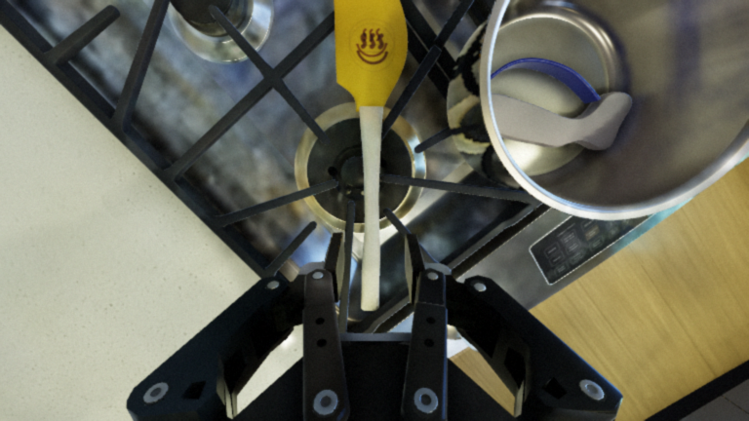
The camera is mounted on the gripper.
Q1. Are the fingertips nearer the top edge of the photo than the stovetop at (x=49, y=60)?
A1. no

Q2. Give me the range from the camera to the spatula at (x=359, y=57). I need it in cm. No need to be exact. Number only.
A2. 23

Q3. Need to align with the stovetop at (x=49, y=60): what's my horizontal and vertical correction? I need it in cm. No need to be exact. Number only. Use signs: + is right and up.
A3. [-28, +11]

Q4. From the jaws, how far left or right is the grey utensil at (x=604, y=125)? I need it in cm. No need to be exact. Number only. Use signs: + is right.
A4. +19

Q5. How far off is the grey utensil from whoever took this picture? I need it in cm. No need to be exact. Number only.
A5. 23

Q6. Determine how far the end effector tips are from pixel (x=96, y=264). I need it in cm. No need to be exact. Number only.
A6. 36

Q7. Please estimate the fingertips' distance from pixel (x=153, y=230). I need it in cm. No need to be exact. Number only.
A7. 29

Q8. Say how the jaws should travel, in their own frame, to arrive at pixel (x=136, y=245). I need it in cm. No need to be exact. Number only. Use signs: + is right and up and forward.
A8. [-28, -8, +13]

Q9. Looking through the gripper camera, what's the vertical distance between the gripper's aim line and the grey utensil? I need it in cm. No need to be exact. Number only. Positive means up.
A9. +6

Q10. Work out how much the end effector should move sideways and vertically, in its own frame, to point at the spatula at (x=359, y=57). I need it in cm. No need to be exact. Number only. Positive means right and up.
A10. [-1, +11]

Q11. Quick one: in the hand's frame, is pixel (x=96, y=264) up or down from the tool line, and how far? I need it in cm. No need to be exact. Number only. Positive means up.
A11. -10

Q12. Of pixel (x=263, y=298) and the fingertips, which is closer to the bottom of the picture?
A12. pixel (x=263, y=298)

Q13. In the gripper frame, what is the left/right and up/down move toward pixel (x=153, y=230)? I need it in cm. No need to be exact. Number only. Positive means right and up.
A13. [-25, -6]

